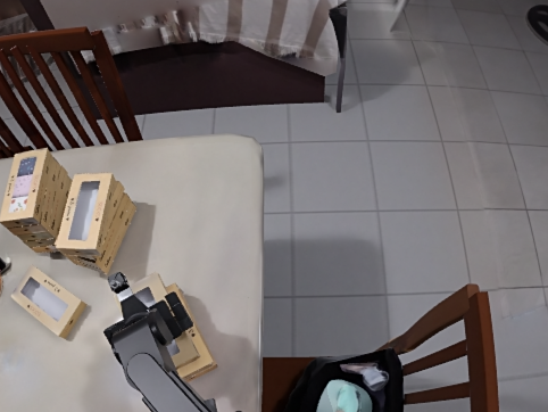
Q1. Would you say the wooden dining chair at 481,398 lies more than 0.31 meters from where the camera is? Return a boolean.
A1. True

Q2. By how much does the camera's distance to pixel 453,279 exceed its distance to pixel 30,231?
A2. 0.80 meters

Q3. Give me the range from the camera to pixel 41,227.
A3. 0.84 meters

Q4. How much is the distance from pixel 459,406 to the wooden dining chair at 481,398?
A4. 1.10 meters

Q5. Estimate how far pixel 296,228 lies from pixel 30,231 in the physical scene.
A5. 1.14 meters

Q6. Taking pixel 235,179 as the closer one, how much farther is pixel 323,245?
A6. 0.74 meters

